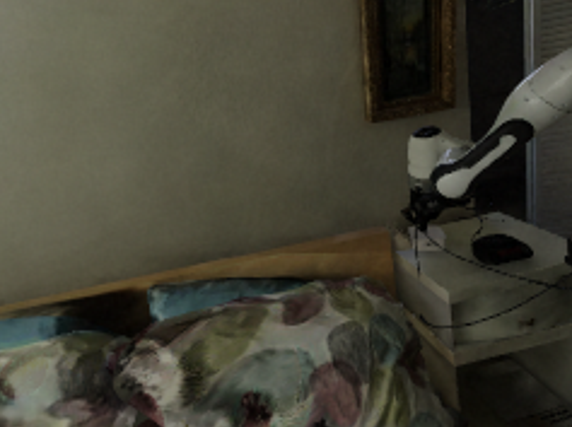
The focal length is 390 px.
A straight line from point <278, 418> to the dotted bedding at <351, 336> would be 26.3 cm long.
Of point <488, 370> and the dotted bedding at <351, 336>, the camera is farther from point <488, 370>.
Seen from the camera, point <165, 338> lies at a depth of 107.4 cm.
